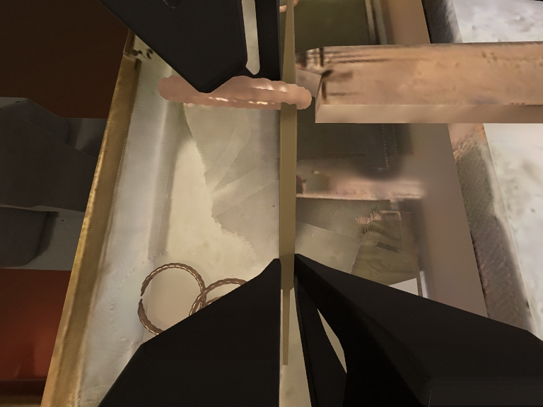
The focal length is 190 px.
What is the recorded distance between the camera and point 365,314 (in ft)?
0.093

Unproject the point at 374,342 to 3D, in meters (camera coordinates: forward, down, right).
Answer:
(0.026, 0.019, 0.014)

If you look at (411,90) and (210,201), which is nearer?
(411,90)

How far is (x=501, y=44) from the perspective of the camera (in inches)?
3.10

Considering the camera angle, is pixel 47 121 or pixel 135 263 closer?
pixel 135 263

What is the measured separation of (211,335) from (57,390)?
18.2 centimetres

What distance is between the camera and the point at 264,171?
181 millimetres

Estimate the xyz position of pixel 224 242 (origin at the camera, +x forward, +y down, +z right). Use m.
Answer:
(0.168, 0.035, -0.042)

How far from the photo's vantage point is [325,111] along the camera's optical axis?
0.078 meters

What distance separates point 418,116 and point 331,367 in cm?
10.2

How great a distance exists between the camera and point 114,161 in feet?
0.489

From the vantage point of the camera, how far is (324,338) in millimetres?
67

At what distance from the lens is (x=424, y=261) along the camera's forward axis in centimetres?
16.3

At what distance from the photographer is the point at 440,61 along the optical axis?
7.7cm

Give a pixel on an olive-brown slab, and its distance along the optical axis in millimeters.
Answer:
[394, 241], 156 millimeters

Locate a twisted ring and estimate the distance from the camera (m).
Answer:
[218, 283], 0.145 m

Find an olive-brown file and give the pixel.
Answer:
[285, 143]

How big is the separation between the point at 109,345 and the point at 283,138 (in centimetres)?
18.3

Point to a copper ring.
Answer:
(252, 95)

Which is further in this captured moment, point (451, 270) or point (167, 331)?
point (451, 270)

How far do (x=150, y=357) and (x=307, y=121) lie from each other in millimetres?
204

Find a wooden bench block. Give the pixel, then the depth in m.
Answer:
(433, 69), 0.077 m
